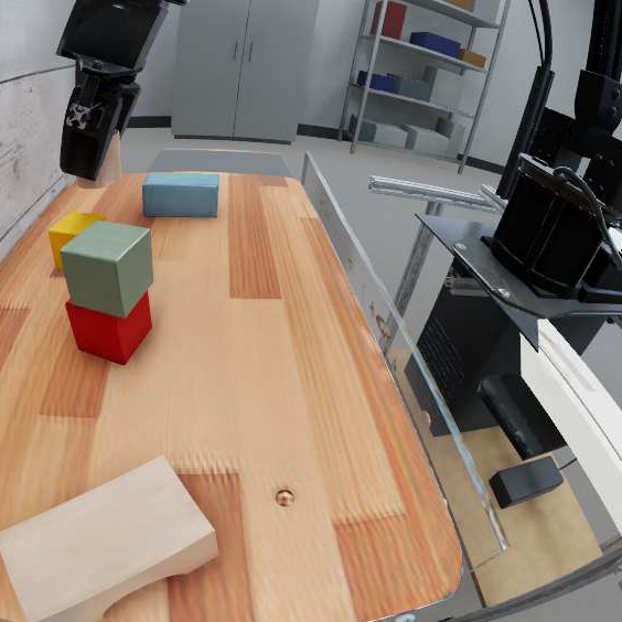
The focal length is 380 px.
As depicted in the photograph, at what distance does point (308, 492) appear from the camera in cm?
13.2

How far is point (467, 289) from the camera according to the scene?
33.3cm

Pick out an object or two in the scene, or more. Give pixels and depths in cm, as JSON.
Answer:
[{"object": "blue block", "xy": [179, 189], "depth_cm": 27.0}, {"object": "green block", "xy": [113, 274], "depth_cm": 13.1}, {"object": "natural wood arch block", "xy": [135, 544], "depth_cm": 8.0}, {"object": "red block", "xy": [120, 331], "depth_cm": 15.1}]

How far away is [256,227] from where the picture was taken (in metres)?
0.291

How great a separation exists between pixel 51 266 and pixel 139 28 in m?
0.159

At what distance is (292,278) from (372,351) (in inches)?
2.93

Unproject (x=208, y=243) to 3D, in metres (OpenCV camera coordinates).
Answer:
(-0.073, -0.049, 0.261)

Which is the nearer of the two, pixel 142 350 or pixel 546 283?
pixel 142 350

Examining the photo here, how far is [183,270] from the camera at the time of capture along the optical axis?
230 mm

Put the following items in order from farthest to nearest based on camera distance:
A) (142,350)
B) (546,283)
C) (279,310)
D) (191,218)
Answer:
1. (191,218)
2. (546,283)
3. (279,310)
4. (142,350)

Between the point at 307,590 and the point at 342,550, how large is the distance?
0.020 m

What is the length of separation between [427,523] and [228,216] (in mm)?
261

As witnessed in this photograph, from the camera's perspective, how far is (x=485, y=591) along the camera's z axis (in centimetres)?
39.0

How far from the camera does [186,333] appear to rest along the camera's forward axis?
0.187 meters

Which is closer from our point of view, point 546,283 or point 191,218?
point 546,283

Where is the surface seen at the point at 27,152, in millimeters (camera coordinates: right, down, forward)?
(-222, -126, 220)

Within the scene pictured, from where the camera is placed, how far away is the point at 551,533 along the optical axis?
46.5 cm

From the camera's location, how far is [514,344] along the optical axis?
0.475m
